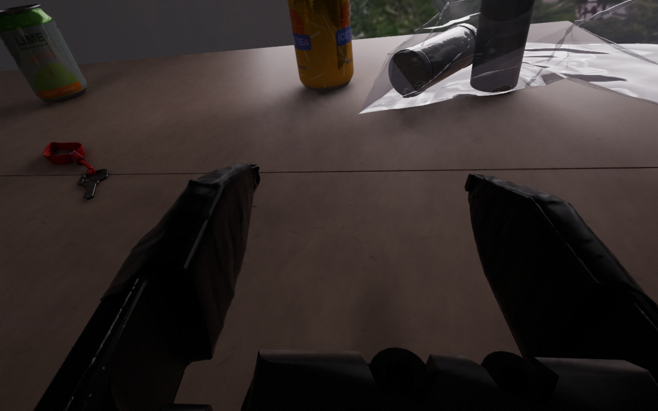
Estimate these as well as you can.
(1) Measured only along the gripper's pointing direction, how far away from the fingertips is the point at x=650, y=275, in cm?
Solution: Roughly 2.3 cm.
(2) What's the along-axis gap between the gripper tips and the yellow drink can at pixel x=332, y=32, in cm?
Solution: The yellow drink can at pixel x=332, y=32 is 31.4 cm ahead.
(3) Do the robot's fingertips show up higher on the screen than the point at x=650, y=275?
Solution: Yes.
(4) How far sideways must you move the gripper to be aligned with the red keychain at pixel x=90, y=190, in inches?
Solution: 8.1 in to the left, approximately.
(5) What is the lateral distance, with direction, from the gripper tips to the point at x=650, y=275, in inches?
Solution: Roughly 5.7 in to the right for the point at x=650, y=275.
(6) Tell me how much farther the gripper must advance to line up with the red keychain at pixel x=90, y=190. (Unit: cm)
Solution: 14.3 cm in the pointing direction.
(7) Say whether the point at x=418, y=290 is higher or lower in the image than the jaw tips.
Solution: In the image, the point at x=418, y=290 appears lower than the jaw tips.
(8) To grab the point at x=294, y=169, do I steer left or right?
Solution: Easy: left.
